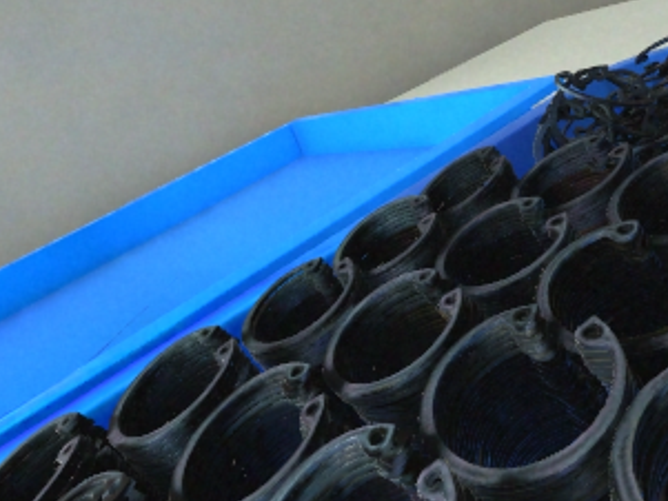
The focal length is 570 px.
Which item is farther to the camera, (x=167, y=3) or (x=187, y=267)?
(x=167, y=3)

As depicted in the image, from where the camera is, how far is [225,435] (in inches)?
5.05

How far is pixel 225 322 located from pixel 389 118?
10.84 inches

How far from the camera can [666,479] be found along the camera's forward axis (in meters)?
0.08

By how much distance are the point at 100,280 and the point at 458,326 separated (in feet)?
1.12

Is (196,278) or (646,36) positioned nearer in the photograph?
(196,278)

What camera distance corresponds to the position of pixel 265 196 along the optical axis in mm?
439

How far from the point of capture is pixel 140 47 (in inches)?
20.34

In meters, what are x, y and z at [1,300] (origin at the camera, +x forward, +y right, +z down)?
(0.409, -0.226, 0.033)

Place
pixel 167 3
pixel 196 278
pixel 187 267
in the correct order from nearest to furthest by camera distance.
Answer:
pixel 196 278 < pixel 187 267 < pixel 167 3

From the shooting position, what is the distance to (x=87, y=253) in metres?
0.44

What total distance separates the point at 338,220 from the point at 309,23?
16.86 inches

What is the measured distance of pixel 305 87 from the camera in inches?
23.51

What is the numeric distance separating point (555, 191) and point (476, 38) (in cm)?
58.6

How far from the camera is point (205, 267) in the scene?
337 millimetres

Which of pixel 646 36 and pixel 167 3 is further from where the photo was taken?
pixel 167 3

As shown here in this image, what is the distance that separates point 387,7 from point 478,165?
0.50 meters

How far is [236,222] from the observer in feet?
1.31

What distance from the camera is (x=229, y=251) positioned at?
0.35 m

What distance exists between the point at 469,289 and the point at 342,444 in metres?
0.05

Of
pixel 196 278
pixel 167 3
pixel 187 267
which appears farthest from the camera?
pixel 167 3

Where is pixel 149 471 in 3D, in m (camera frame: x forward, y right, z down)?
(0.132, -0.040, 0.049)

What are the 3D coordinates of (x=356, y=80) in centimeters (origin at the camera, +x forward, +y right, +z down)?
(62.5, 2.5, -18.8)
